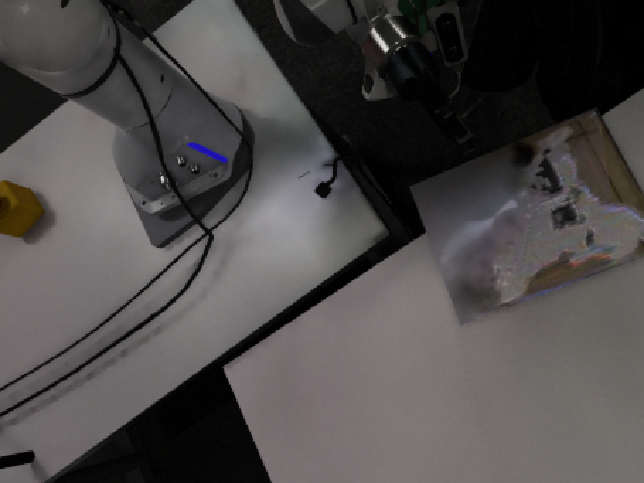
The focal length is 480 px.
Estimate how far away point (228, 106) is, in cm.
75.6
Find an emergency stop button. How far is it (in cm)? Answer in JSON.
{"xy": [19, 206], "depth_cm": 82.5}
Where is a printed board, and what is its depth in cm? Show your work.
Location: (517, 206)
Endpoints: (434, 252), (634, 176)
Size in pixels = √((634 - 434)² + (252 - 176)²) = 214 px
Physical size ≈ 28.7 cm
Depth = focal length · physical size / size in pixels = 480 · 28.7 / 214 = 64.4 cm
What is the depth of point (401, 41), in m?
0.704
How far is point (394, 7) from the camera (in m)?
0.724
